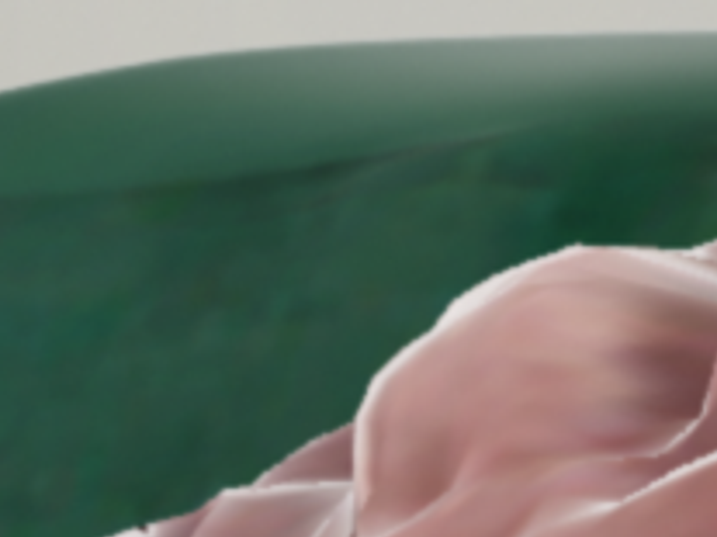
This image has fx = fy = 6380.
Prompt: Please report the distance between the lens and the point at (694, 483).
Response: roughly 35 cm

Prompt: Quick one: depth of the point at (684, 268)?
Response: roughly 40 cm

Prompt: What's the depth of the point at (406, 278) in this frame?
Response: roughly 53 cm

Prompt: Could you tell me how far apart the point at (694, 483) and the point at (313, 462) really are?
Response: roughly 8 cm

